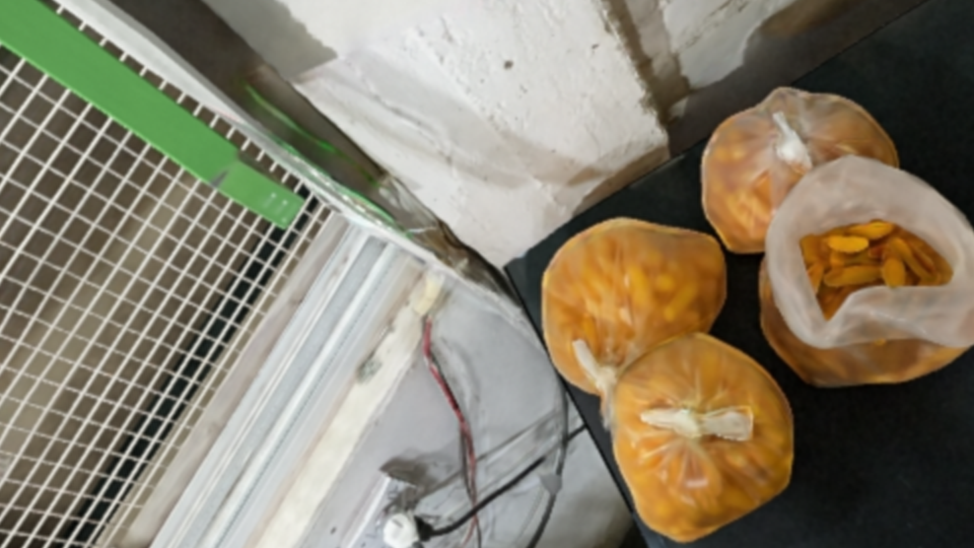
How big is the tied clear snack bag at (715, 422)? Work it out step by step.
Physical size ≈ 14.3 cm
Edges: (621, 470), (780, 390)
Size in pixels = √((780 − 621)² + (470 − 390)²) = 178 px
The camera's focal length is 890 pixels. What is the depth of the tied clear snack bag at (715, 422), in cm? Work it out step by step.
Depth = focal length × physical size / size in pixels = 890 × 14.3 / 178 = 71.5 cm
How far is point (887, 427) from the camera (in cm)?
73.7
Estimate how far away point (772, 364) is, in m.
0.800
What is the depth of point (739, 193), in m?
0.789
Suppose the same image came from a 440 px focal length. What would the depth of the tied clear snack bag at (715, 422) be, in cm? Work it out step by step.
Depth = focal length × physical size / size in pixels = 440 × 14.3 / 178 = 35.3 cm
